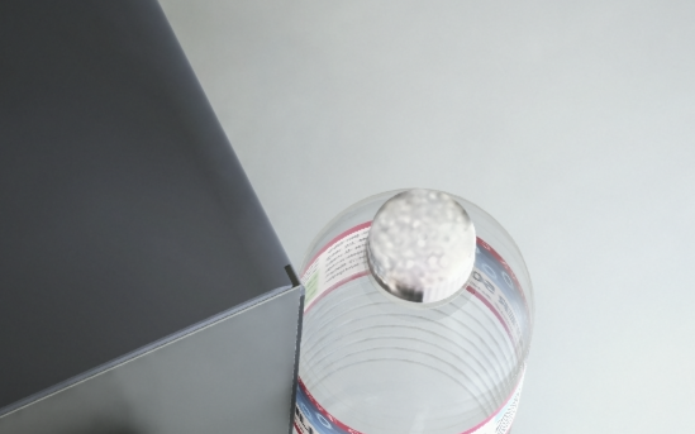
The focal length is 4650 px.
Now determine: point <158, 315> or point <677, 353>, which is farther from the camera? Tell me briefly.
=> Depth comparison of point <158, 315> and point <677, 353>: the farther is point <677, 353>.
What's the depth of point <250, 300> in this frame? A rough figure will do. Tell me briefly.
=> Point <250, 300> has a depth from the camera of 4 feet.
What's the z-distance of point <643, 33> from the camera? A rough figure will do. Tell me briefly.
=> Point <643, 33> has a depth from the camera of 5 feet.
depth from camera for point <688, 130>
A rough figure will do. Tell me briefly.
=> Point <688, 130> lies at roughly 5 feet from the camera.
